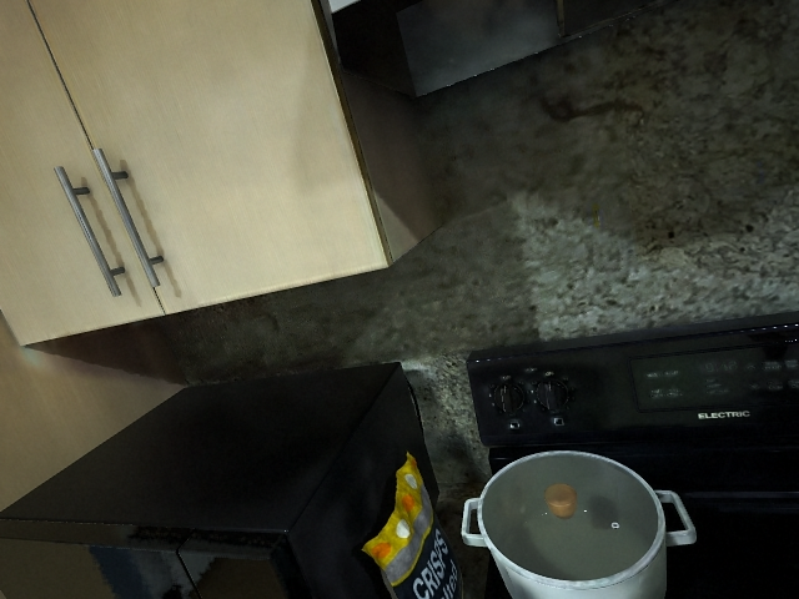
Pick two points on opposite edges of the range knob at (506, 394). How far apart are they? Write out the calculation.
True size ≈ 5.1 cm
Endpoints: (498, 386), (519, 407)
Size in pixels = √((519 - 498)² + (407 - 386)²) = 30 px
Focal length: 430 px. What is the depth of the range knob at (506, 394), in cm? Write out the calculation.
Distance = focal length × true size / size in pixels = 430 × 5.1 / 30 = 73.1 cm
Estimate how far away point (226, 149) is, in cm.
55.2
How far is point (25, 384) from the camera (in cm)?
83.7
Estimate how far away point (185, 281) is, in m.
0.648
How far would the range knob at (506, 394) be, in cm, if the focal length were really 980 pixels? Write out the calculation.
Distance = focal length × true size / size in pixels = 980 × 5.1 / 30 = 166.6 cm
